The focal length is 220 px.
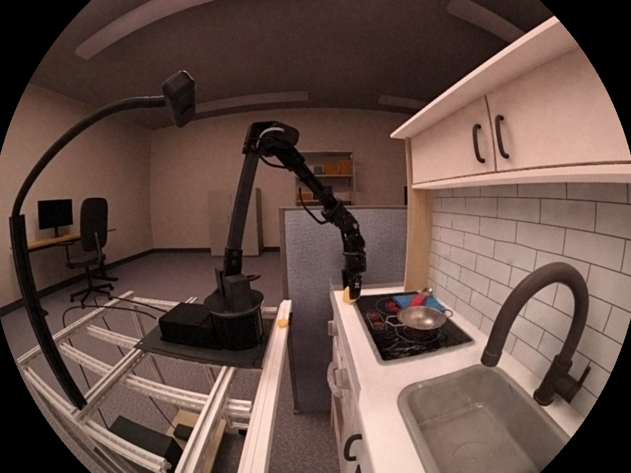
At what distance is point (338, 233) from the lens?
67.6 cm

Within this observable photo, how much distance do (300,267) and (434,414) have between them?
54.0 cm

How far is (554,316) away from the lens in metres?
0.168

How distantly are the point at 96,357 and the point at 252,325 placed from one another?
1.580 m

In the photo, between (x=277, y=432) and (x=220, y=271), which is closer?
(x=220, y=271)

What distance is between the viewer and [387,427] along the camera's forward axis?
181 mm

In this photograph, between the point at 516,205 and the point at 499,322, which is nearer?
the point at 499,322

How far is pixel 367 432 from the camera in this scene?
177mm

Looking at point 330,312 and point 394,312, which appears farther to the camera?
point 330,312

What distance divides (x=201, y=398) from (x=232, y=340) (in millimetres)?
111

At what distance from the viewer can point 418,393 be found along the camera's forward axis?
9.09 inches

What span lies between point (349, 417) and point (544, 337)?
349 mm

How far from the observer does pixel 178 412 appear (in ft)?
1.973

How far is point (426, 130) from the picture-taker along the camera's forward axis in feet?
1.413

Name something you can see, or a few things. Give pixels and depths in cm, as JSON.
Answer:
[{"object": "silver wok", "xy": [417, 325], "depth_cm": 39.2}, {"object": "tap spout", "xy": [533, 280], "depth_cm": 14.2}, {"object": "cupboard door", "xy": [467, 129], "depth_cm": 29.0}]

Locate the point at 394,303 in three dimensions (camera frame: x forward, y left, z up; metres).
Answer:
(0.506, -0.191, -0.162)

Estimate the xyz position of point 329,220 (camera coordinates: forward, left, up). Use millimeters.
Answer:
(486, -30, 34)
